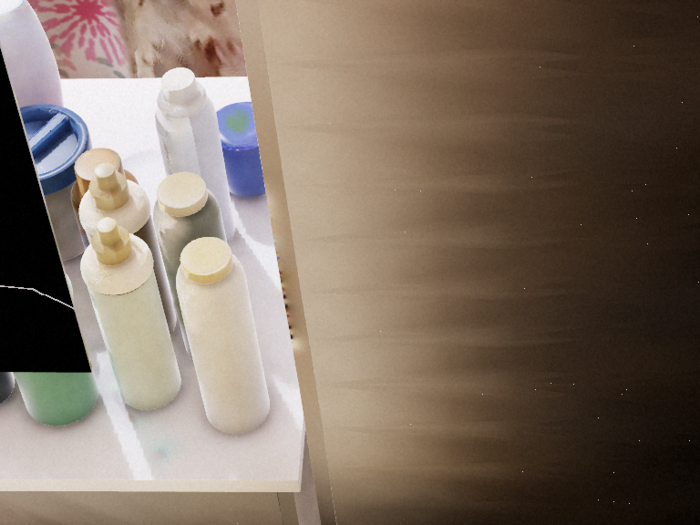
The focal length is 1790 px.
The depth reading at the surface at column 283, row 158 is 1.050 metres.
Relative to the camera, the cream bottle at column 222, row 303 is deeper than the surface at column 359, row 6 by 0.232 metres.
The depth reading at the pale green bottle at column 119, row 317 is 1.241 metres.
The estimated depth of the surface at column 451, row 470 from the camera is 1.280 metres.
